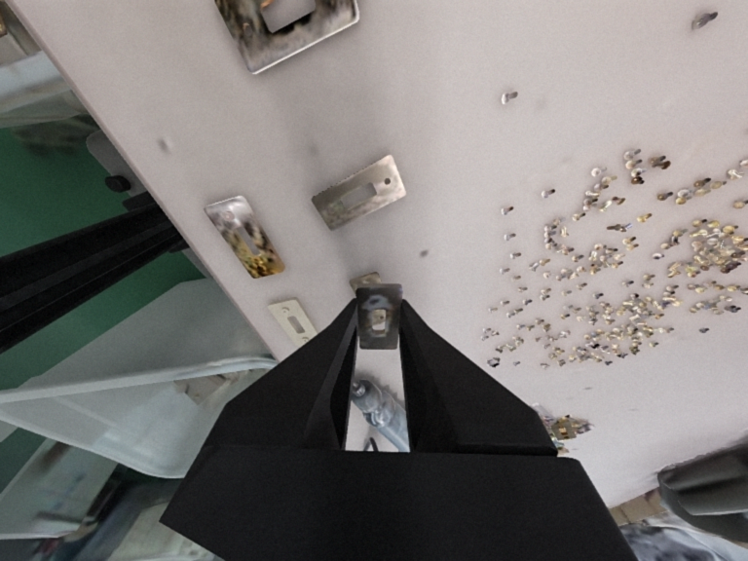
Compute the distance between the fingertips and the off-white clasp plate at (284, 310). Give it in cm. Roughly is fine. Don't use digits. Seven centimetres.
